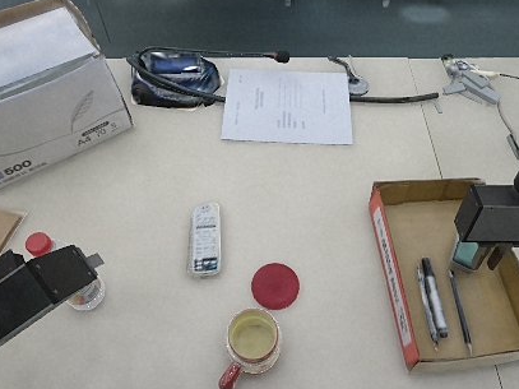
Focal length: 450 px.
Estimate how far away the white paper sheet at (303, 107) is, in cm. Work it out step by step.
Actual size: about 29.5 cm
Edge pixels: (226, 104), (350, 109)
Apparent size = sqrt((350 - 226)^2 + (109 - 104)^2) = 124 px
Depth = focal length * actual size / apparent size = 450 * 29.5 / 124 = 107.1 cm
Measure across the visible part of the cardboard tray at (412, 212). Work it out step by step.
Actual size: about 35.3 cm
Edge pixels: (438, 178), (482, 367)
Apparent size = sqrt((482 - 438)^2 + (367 - 178)^2) = 194 px
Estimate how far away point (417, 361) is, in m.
0.723
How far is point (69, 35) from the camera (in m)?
0.913
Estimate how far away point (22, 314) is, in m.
0.386
